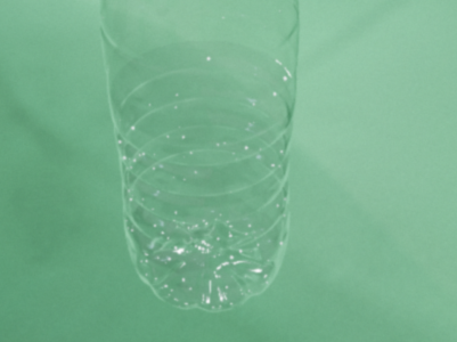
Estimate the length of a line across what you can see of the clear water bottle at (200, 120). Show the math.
True span ≈ 5.5 cm
Edge pixels: (113, 120), (292, 120)
Apparent span = 292 - 113 = 179 px
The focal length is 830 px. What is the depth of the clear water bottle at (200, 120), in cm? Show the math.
Distance = focal length * true span / apparent span = 830 * 5.5 / 179 = 25.5 cm
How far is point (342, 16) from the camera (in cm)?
45.9
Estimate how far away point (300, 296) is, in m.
0.308
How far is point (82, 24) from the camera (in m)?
0.451
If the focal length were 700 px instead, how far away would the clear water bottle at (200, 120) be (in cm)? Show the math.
Distance = focal length * true span / apparent span = 700 * 5.5 / 179 = 21.5 cm
